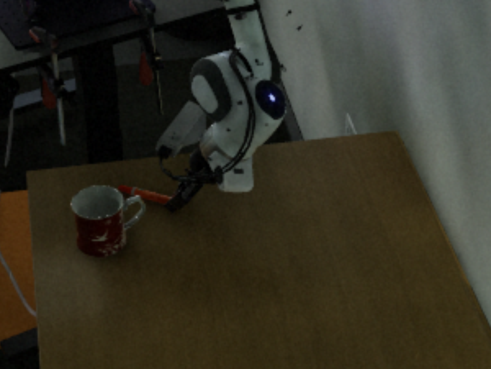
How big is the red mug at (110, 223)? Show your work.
Actual size ≈ 12.6 cm
Opposite edges: (105, 185), (115, 254)
Size in pixels = √((115 − 105)² + (254 − 185)²) = 70 px
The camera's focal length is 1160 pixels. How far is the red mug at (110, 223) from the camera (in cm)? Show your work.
Depth = focal length × actual size ÷ size in pixels = 1160 × 12.6 ÷ 70 = 208.8 cm
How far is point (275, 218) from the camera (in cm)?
219.8
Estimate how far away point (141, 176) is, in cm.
228.4
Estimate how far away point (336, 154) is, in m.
2.351
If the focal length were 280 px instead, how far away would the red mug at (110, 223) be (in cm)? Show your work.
Depth = focal length × actual size ÷ size in pixels = 280 × 12.6 ÷ 70 = 50.4 cm
